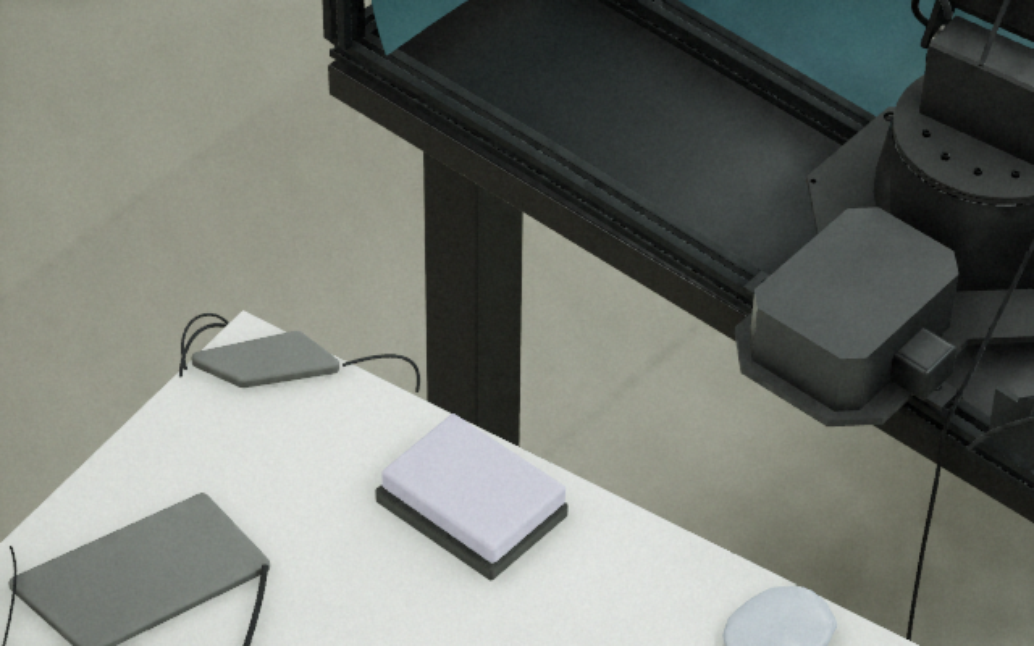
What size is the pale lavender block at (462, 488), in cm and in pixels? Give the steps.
Actual span ≈ 9.5 cm
Opposite edges: (407, 450), (538, 541)
Span in the image = √((538 - 407)² + (541 - 450)²) = 160 px
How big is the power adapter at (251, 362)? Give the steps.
Actual span ≈ 7.7 cm
Opposite edges: (202, 370), (327, 350)
Span in the image = √((327 - 202)² + (370 - 350)²) = 127 px
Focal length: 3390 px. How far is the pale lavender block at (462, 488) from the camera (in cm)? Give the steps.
Depth = focal length · actual span / span in the image = 3390 · 9.5 / 160 = 201.3 cm
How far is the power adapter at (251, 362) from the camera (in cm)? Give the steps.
Depth = focal length · actual span / span in the image = 3390 · 7.7 / 127 = 205.5 cm
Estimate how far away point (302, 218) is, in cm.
317.3
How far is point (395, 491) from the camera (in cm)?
198.4
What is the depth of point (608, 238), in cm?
213.7
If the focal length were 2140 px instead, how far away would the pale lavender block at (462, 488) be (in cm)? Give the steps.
Depth = focal length · actual span / span in the image = 2140 · 9.5 / 160 = 127.1 cm
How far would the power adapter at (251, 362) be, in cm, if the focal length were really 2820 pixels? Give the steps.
Depth = focal length · actual span / span in the image = 2820 · 7.7 / 127 = 171.0 cm
